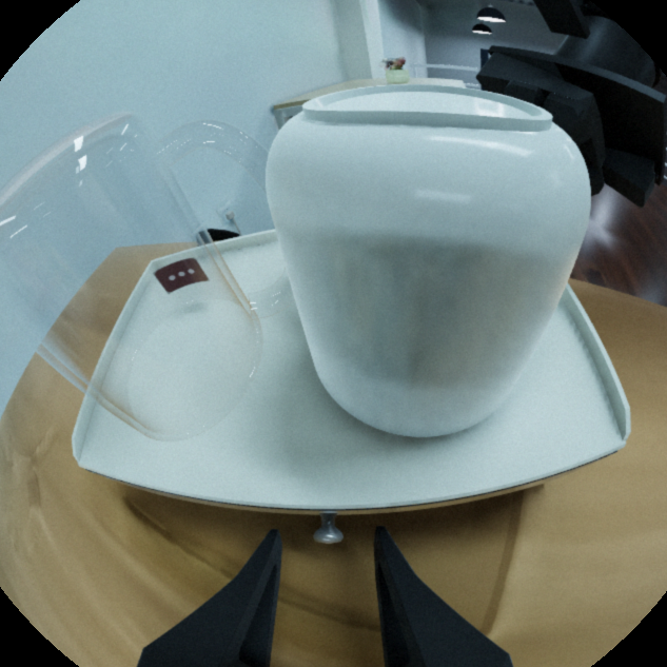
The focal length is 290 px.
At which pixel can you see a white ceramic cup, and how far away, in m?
[388, 257], 0.036 m

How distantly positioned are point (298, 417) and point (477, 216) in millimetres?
81

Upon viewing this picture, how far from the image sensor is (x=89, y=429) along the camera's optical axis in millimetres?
101

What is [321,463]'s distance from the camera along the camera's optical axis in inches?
3.24

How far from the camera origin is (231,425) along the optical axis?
0.095 meters

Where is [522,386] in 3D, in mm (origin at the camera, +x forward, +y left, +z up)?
(84, -65, -18)

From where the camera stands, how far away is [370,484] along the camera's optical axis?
0.076m

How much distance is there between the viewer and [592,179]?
9.1 cm

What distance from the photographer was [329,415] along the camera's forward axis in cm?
9.2

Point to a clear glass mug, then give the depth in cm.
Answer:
(105, 211), 4.3 cm

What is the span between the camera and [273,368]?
0.349 feet

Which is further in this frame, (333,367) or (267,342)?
(267,342)

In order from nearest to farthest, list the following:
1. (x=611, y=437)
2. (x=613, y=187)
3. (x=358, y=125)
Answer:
(x=358, y=125)
(x=611, y=437)
(x=613, y=187)

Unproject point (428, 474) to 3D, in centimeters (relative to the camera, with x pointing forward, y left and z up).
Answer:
(7.5, -2.8, -4.1)

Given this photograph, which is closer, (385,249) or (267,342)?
(385,249)

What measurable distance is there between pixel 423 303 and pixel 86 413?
0.507 ft

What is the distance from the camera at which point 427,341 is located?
0.046 meters

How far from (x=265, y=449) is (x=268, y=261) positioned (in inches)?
3.84

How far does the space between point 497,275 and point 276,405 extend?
0.270 feet
